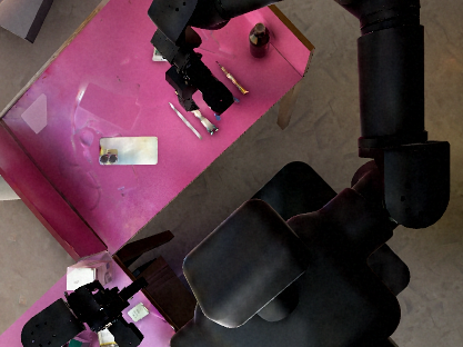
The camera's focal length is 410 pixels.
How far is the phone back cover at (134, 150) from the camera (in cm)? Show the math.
Real size ≈ 16.6 cm
Edge pixels: (98, 150), (157, 150)
Size in the image = 157 - 98 = 59 px
Distance from the camera = focal length · real size / size in the image = 410 · 16.6 / 59 = 115.4 cm
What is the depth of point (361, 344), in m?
0.562
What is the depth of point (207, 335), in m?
0.613
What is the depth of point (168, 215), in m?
1.880
